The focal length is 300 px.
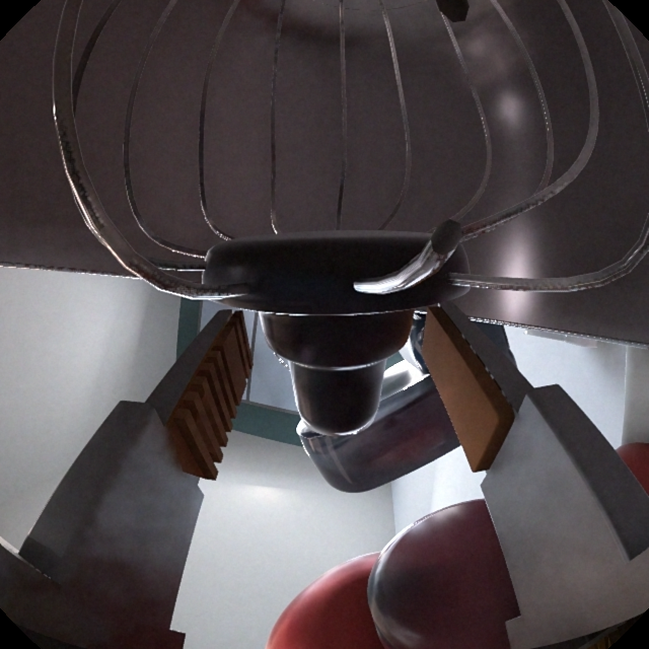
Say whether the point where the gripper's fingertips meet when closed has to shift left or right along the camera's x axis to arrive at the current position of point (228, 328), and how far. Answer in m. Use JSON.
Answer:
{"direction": "left", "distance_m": 0.024}

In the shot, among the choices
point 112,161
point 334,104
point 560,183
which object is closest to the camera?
point 560,183

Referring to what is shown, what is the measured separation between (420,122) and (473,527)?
0.189m

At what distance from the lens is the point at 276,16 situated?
9.8cm

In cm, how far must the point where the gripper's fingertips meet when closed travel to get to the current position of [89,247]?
11.5

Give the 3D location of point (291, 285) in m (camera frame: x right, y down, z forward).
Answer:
(-0.004, -0.005, 0.036)

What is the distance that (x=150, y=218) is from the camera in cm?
12.2

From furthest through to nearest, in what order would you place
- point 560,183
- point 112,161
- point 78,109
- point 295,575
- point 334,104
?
point 295,575
point 334,104
point 112,161
point 78,109
point 560,183

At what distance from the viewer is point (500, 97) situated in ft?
0.330

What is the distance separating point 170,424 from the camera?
3.8 cm

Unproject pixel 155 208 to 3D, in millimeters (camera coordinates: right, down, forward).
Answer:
(-84, -57, 123)

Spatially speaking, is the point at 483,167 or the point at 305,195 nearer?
the point at 483,167

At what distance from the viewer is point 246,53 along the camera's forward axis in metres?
0.112

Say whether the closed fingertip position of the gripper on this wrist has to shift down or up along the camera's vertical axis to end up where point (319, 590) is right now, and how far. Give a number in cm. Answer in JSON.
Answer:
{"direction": "down", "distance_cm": 9.6}

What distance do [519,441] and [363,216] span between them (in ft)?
0.483

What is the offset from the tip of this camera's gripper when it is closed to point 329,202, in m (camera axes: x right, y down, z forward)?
(0.000, -0.072, 0.087)

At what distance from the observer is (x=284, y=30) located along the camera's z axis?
0.107 meters

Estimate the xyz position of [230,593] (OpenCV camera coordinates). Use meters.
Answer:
(-0.503, 1.443, 1.070)

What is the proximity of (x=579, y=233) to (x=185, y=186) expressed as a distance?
0.605 feet

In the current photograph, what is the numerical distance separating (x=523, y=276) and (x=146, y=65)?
20.4 centimetres

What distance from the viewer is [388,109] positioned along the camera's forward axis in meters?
0.139

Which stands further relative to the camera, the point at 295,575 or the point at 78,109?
the point at 295,575

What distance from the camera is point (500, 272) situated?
12.2 centimetres

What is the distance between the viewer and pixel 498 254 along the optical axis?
0.401ft

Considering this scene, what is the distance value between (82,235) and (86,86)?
0.220 feet

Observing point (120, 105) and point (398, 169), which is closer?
point (120, 105)

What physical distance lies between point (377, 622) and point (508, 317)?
12.7cm
